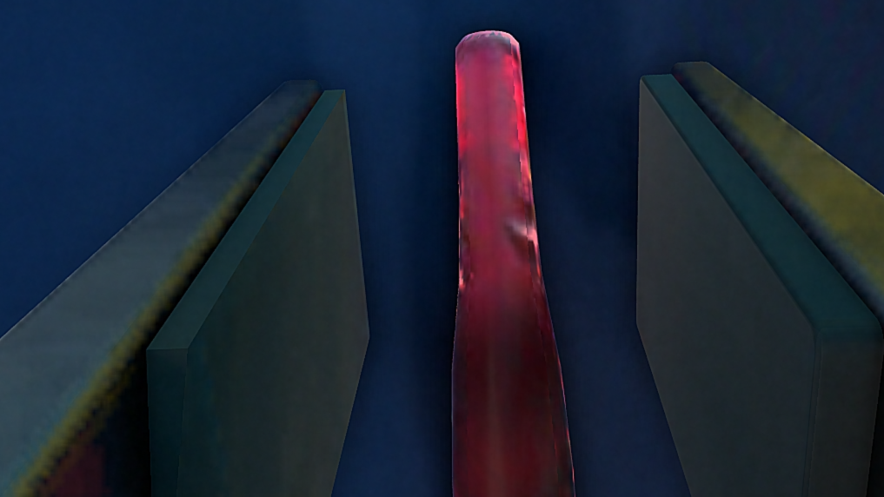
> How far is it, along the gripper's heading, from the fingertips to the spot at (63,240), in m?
The spot at (63,240): 0.008 metres.
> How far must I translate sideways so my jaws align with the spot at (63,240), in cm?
5.1 centimetres left.
